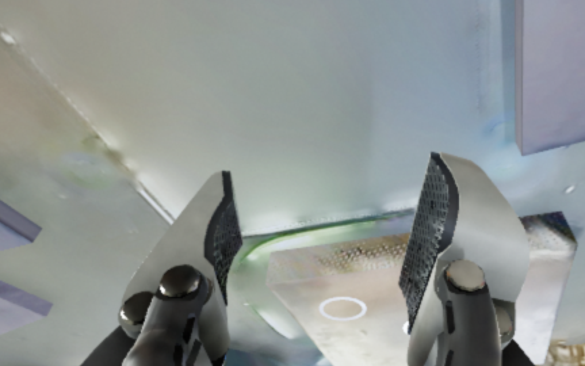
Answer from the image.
- Depth check: which is nearer the camera, the point at column 503, row 225 or the point at column 551, row 246? Answer in a sentence.
- Of the point at column 551, row 246 and the point at column 503, row 225, the one nearer the lens is the point at column 503, row 225.
- How far away from the viewer does the point at column 425, row 183 sit? Answer in a sentence.
- The depth of the point at column 425, row 183 is 10.1 centimeters.
- How much distance separates the camera from the point at column 209, row 182? Answer in a sentence.
- Looking through the camera, the point at column 209, row 182 is about 12.0 centimeters away.
